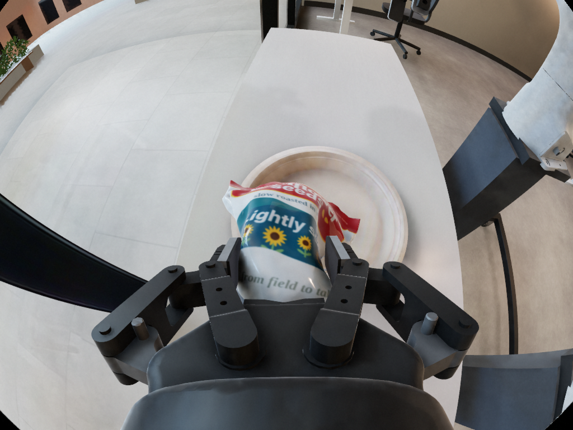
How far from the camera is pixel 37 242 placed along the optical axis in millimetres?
107

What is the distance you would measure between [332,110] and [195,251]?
0.331 metres

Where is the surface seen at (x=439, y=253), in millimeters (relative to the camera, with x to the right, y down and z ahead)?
(213, 54, 288)

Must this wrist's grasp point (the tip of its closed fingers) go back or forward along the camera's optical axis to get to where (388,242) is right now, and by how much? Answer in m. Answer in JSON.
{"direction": "forward", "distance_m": 0.131}

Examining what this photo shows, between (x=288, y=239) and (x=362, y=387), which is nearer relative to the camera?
(x=362, y=387)

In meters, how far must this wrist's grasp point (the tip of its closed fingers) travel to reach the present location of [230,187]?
0.092

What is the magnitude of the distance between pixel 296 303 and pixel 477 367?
51.8 cm

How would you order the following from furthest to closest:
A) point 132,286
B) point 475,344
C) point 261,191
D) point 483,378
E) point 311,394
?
1. point 475,344
2. point 483,378
3. point 132,286
4. point 261,191
5. point 311,394

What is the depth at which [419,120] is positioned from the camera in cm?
40.9

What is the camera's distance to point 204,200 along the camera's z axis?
0.318m

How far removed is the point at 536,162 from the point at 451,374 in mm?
473

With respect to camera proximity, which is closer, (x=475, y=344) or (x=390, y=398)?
(x=390, y=398)

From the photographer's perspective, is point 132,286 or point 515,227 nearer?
point 132,286

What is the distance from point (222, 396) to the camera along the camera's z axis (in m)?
0.025

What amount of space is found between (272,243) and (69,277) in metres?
0.177

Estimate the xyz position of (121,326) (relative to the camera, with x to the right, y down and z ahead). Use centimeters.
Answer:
(-5.7, 3.9, 6.4)

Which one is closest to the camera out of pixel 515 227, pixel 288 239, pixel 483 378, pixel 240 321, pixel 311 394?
pixel 311 394

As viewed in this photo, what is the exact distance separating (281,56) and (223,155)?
33.6 cm

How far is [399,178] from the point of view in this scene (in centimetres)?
34.2

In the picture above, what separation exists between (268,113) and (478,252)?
134.4 centimetres

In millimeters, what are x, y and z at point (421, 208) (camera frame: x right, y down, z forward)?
(198, -10, 319)

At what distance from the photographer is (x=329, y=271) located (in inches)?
5.66

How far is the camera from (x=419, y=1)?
16.8cm

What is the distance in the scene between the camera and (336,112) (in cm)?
40.4

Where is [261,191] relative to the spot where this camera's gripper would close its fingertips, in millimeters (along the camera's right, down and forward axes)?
(-16, -41, 19)

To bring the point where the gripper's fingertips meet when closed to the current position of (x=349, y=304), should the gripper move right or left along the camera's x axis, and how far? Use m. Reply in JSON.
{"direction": "right", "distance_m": 0.023}

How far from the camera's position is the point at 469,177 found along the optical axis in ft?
1.450
